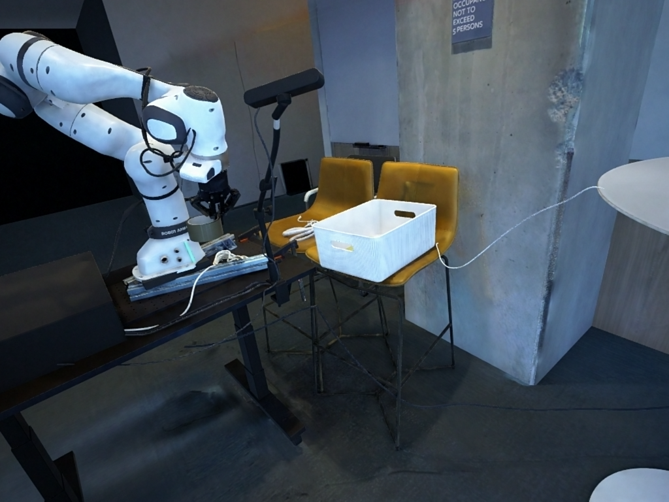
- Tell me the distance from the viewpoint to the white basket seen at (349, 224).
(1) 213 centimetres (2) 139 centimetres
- 2
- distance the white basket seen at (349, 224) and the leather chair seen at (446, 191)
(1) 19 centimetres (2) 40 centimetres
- 2
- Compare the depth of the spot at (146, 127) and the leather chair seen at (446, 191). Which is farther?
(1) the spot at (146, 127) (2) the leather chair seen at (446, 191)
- 2
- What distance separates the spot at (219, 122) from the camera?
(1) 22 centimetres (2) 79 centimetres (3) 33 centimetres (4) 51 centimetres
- 2
